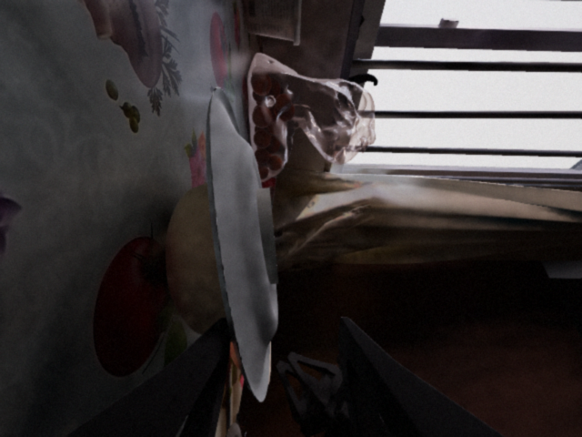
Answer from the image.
does the camera sit more than 0.07 m from the white plate at pixel (243, 212)
[a] No [b] Yes
Answer: b
How far is the spot at (75, 231) from me, looking through this camera?
[a] 0.100 m [b] 0.039 m [c] 0.062 m [d] 0.160 m
Answer: a
Estimate the distance from the camera to the spot at (171, 182).
[a] 0.176 m [b] 0.083 m
Answer: a
The spot at (115, 138) closer than the spot at (491, 391)?
[a] No [b] Yes
Answer: b
What's the distance to the spot at (541, 233) from the camera position?
[a] 0.994 m [b] 0.590 m [c] 1.674 m
Answer: a
What's the 3D distance the spot at (491, 391) to the white plate at pixel (243, 212)?
[a] 1.391 m [b] 2.437 m
Answer: a
Of the spot at (412, 233) and the spot at (495, 411), is the latter farther from the camera?
[a] Yes [b] No
Answer: a
